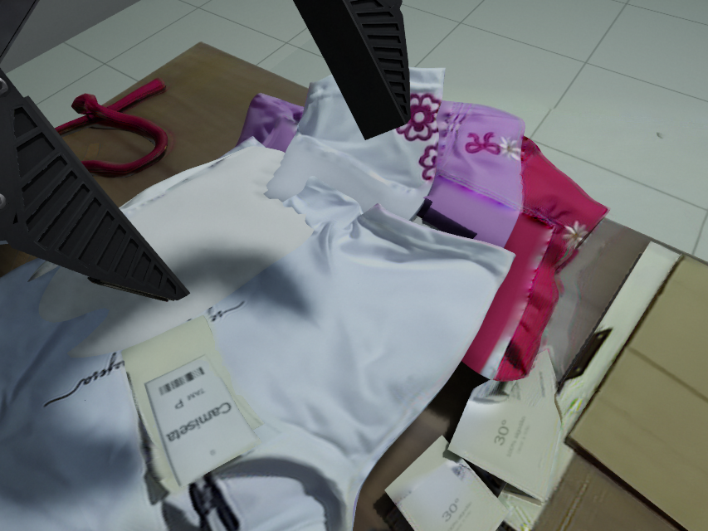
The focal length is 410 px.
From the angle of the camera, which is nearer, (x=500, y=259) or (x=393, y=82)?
(x=393, y=82)

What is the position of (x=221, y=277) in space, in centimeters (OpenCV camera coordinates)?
(-8.5, 0.8, 25.8)

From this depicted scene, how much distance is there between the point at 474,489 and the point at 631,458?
10.1 cm

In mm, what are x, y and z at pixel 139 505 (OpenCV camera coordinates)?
(-98, 110, 184)

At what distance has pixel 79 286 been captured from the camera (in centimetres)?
25.0

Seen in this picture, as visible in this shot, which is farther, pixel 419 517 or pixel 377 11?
pixel 419 517

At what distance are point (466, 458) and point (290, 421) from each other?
0.117m

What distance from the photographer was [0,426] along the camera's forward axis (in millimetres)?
205

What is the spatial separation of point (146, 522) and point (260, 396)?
7.3 cm

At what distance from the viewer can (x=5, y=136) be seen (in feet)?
0.315

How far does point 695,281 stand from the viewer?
328mm

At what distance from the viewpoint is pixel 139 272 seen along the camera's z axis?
0.114 metres

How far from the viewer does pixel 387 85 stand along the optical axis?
16.5cm

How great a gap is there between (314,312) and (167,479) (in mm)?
112

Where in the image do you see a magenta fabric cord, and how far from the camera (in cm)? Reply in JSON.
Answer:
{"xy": [160, 137], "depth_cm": 42.0}

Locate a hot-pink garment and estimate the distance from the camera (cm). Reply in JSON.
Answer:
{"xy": [519, 388], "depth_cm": 28.4}

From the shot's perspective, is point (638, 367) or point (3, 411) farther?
point (638, 367)

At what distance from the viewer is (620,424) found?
278mm

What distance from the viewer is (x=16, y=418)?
206mm
